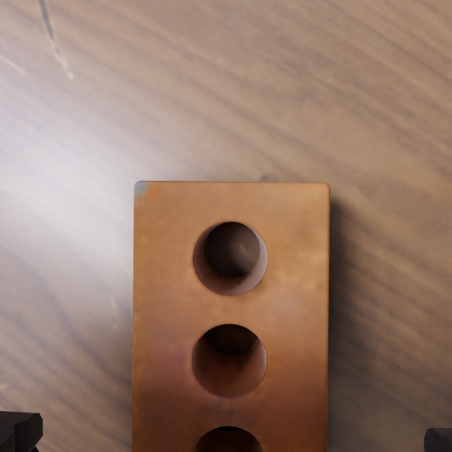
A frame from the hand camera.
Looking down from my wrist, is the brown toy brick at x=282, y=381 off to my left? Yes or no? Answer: No.
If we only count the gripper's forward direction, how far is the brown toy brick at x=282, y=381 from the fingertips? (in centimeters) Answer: 3 centimeters.
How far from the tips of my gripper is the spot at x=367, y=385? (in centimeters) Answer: 8 centimeters.
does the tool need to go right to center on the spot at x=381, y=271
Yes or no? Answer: Yes.
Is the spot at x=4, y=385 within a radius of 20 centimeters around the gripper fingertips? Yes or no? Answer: Yes.
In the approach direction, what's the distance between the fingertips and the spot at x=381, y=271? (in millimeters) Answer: 68 millimeters.
